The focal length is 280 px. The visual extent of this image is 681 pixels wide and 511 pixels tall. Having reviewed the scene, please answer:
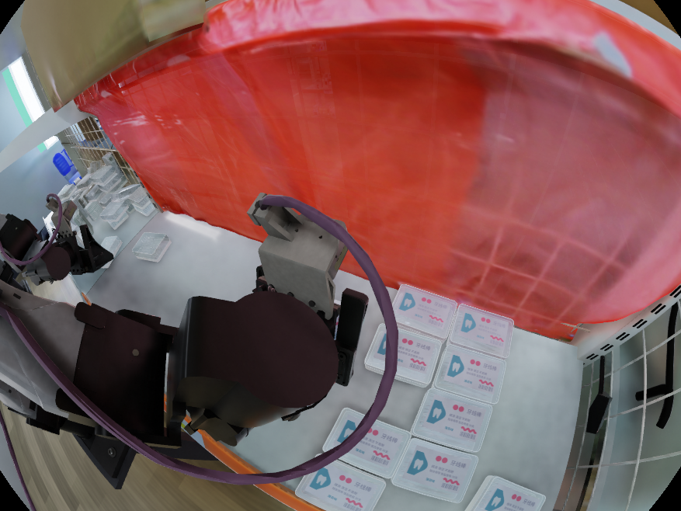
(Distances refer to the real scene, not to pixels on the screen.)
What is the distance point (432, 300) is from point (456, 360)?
85 mm

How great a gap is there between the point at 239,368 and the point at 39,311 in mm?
121

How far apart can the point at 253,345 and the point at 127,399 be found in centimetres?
9.0

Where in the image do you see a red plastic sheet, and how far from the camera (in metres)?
(536, 29), 0.066 metres

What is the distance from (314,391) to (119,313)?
0.143m

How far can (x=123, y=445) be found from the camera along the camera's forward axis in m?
0.231

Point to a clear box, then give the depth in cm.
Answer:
(450, 419), 24.6 cm

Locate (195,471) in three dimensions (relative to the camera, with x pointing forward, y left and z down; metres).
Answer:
(0.094, 0.071, 0.106)

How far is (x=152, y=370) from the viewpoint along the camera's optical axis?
5.14 inches

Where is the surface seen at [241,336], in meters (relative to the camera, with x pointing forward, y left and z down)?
(0.105, 0.040, 0.033)

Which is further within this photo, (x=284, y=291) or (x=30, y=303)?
(x=284, y=291)

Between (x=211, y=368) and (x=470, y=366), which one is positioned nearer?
(x=211, y=368)

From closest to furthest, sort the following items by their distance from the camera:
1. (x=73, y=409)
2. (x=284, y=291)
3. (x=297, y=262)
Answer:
(x=73, y=409)
(x=297, y=262)
(x=284, y=291)

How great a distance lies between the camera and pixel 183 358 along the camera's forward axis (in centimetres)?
8.8

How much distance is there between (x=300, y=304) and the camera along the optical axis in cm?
13.6

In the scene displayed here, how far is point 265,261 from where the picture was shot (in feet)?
0.665

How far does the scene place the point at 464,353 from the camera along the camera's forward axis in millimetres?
291

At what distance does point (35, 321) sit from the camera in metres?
0.077

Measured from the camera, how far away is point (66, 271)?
316 millimetres
